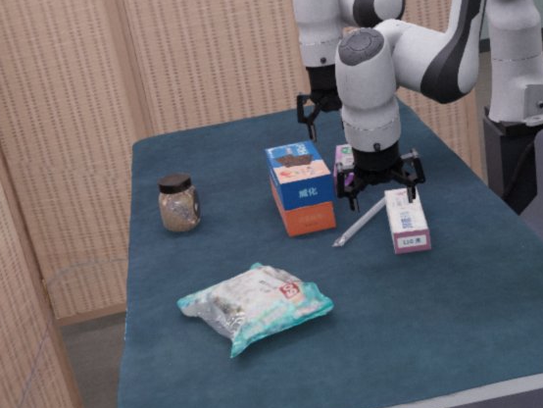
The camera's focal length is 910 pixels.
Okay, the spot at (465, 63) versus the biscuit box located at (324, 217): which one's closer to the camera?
The spot at (465, 63).
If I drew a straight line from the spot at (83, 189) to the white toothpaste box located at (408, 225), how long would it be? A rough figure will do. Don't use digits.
One hundred fifty-eight centimetres.
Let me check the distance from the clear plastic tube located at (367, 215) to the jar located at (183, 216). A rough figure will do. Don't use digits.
Thirty-six centimetres.
